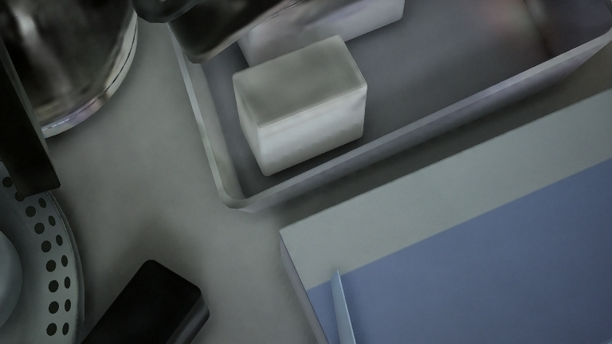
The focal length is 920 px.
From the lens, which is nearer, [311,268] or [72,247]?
[311,268]

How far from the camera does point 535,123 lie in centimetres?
50.6

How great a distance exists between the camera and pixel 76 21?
49.9 cm

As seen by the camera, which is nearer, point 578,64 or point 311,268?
point 311,268

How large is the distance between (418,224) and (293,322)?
101mm

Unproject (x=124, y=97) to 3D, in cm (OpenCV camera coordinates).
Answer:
(-11.7, -4.8, 59.3)

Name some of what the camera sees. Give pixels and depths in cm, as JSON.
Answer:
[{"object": "small white block", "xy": [318, 97], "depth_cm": 51.1}]

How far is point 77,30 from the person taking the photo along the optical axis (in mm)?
503

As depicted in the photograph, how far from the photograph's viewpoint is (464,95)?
58.6 cm

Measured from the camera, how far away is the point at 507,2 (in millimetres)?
614

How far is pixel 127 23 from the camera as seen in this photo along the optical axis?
55.0 cm

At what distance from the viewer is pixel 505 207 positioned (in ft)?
1.606

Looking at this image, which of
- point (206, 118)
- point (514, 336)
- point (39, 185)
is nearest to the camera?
point (514, 336)

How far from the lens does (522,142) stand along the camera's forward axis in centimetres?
50.2

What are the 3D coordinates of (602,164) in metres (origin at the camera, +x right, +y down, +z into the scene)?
(0.160, -0.004, 0.496)

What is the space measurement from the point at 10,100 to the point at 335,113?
17.9cm

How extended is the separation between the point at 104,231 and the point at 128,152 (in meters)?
0.054

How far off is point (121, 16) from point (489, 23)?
0.241 m
